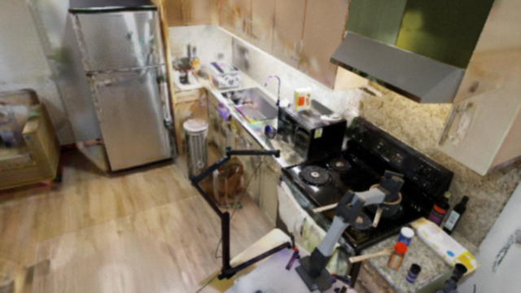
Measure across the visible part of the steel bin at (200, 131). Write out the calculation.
True span ≈ 22.9 cm
Edge pixels: (185, 150), (208, 150)
Apparent span = 208 - 185 = 23 px
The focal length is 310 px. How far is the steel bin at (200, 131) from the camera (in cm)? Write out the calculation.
Depth = focal length * true span / apparent span = 310 * 22.9 / 23 = 308.7 cm
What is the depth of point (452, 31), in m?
1.314
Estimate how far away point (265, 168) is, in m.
2.641
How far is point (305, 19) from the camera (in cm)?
215.4
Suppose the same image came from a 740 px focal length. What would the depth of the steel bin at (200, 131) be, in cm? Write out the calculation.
Depth = focal length * true span / apparent span = 740 * 22.9 / 23 = 736.8 cm
